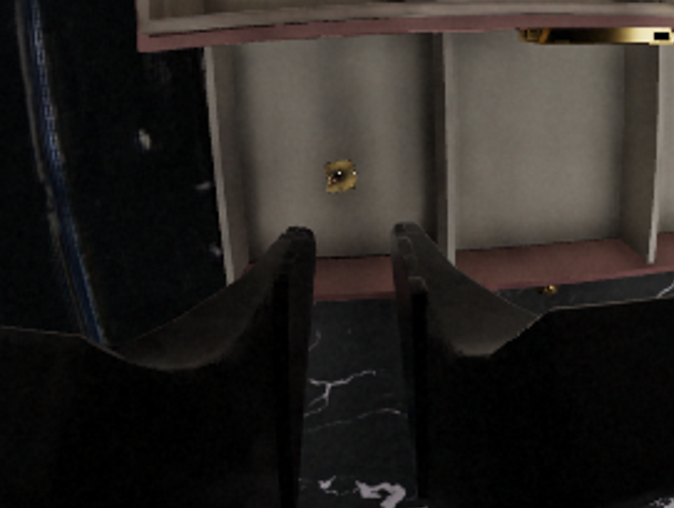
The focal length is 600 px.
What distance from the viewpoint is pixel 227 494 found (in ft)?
0.239

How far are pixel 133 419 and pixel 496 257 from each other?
0.600 feet

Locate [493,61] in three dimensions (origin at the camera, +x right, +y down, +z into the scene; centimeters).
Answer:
(5.4, -6.6, 19.4)

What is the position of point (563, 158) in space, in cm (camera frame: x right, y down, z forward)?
(8.3, -3.3, 20.5)

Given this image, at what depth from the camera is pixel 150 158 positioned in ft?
0.723

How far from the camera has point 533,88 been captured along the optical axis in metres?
0.197

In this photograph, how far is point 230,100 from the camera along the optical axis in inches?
7.67

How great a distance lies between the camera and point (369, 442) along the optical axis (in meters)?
0.260

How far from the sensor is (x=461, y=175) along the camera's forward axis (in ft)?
0.685

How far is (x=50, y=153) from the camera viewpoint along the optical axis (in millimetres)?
221

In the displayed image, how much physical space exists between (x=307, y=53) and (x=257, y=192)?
0.053 meters

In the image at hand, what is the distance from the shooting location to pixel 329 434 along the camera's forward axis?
25.9 cm

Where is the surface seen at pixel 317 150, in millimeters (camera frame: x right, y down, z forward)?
(-7, -36, 207)

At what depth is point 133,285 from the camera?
0.788ft
